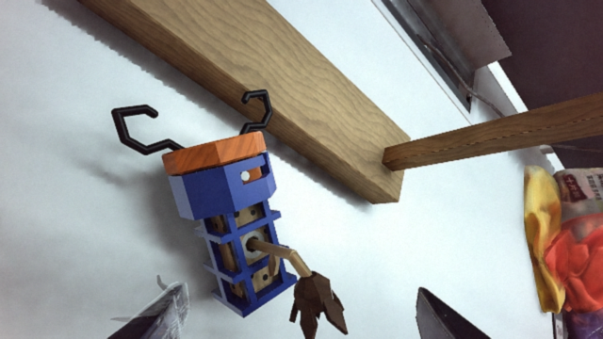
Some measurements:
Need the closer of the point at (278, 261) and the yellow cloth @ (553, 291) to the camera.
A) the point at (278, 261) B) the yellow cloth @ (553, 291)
A
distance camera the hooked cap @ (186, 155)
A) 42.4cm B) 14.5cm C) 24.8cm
B
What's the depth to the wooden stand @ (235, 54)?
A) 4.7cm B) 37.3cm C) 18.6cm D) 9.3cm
C
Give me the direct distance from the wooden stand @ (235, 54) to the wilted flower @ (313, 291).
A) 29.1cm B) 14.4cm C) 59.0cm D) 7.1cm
B
